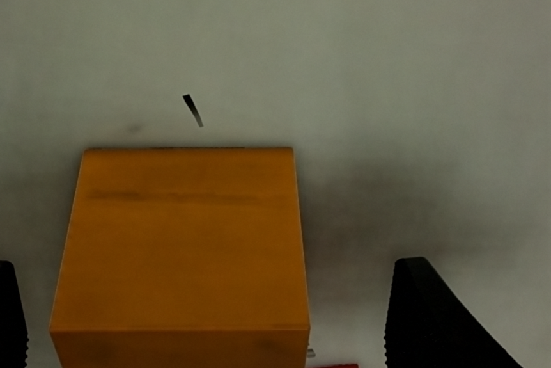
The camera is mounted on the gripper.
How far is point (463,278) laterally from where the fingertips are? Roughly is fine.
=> 2 inches right
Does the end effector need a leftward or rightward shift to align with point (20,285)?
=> Left
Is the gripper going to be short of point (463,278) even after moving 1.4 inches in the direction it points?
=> No
